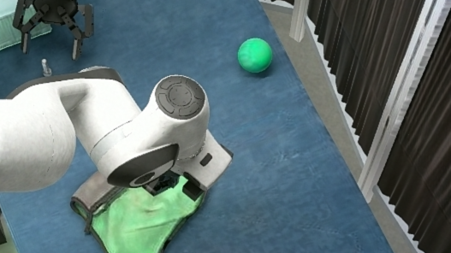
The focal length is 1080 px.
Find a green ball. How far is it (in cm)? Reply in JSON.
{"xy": [251, 56], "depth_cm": 197.0}
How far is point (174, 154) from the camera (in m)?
1.498
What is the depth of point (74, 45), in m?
1.972
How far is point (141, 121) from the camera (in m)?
1.470
